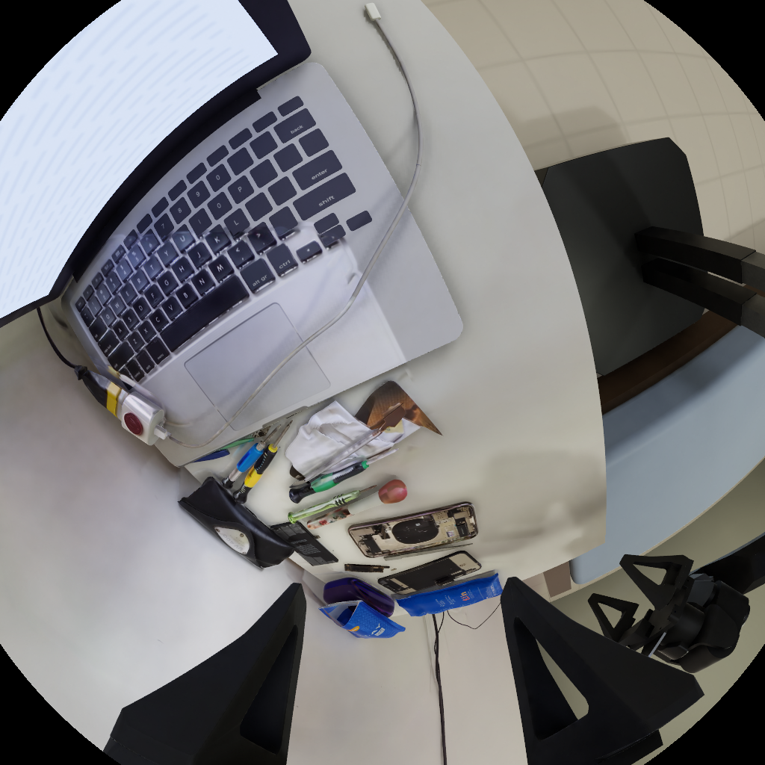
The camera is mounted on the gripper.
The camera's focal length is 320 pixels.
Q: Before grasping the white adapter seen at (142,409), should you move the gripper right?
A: no
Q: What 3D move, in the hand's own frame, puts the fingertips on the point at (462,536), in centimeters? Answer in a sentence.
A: It's 9.0 cm to the right, 18.4 cm down and 22.0 cm forward in the gripper's frame.
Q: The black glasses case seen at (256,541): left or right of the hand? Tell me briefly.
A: Left, judging by the image.
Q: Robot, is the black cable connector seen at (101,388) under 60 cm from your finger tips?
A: yes
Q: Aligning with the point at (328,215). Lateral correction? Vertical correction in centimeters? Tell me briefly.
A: It needs 4.3 cm to the left and 15.0 cm up.
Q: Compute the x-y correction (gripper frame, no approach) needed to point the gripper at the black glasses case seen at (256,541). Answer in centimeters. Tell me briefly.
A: It's 16.3 cm to the left and 18.4 cm down.
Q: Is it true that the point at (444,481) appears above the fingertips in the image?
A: Yes.
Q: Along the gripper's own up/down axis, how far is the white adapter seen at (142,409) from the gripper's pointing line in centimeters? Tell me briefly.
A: I'd say 1.1 cm up.
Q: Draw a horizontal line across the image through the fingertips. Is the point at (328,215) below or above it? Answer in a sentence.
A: In the image, the point at (328,215) is above the fingertips.
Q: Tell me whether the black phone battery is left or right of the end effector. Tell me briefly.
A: That's left.
